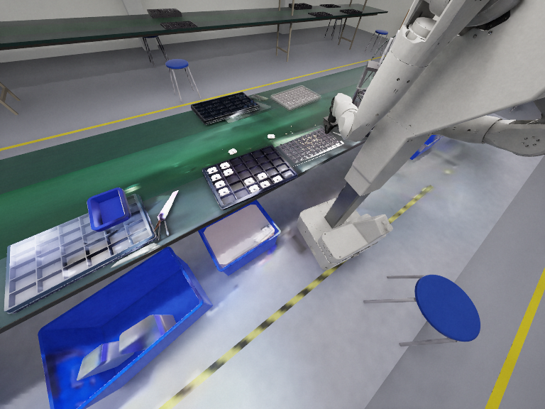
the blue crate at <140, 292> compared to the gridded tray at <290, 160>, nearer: The gridded tray
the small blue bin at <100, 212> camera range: 765mm
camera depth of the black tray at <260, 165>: 1010mm
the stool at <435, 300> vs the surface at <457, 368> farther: The surface at <457, 368>
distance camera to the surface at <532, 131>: 569mm
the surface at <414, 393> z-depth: 1066mm
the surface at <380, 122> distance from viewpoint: 729mm
